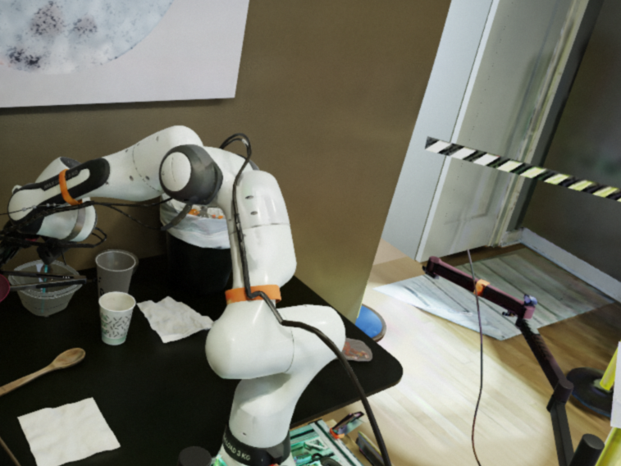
| more remote of the tall translucent plastic cup at column 117, row 267 and the flat white napkin at column 67, row 436 | the tall translucent plastic cup |
| measured depth of the spot at pixel column 32, row 94 | 1.73 meters |
| the crumpled white tissue at column 168, row 317 ↔ the flat white napkin at column 67, row 436 distance | 0.50 meters |
| estimated depth of the wooden spoon at column 61, row 359 | 1.73 meters |
| the patterned paper cup at column 114, row 322 depth estimate | 1.79 meters |
